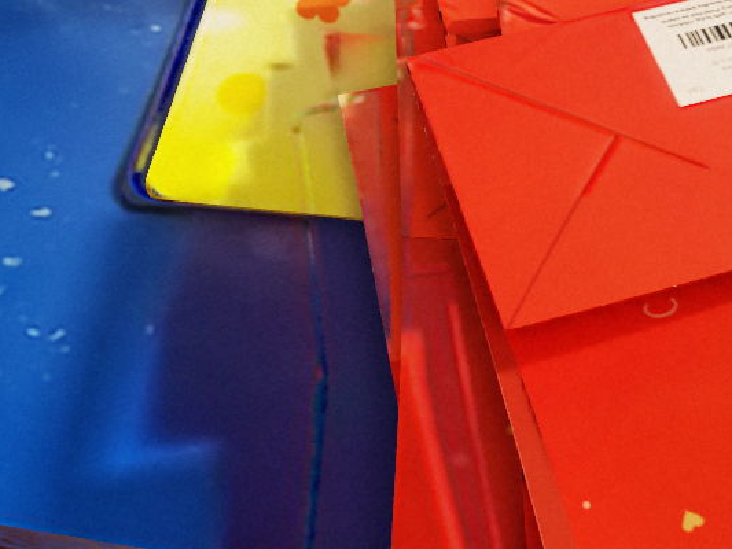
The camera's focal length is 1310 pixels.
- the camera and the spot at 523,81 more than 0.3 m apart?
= yes
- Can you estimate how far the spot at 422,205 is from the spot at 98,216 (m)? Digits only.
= 0.139
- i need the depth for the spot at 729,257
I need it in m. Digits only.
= 0.383
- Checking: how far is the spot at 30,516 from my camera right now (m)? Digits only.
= 0.465
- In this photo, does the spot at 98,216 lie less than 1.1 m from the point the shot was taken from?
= yes
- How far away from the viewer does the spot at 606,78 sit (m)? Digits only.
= 0.438
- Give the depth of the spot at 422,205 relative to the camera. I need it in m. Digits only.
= 0.466
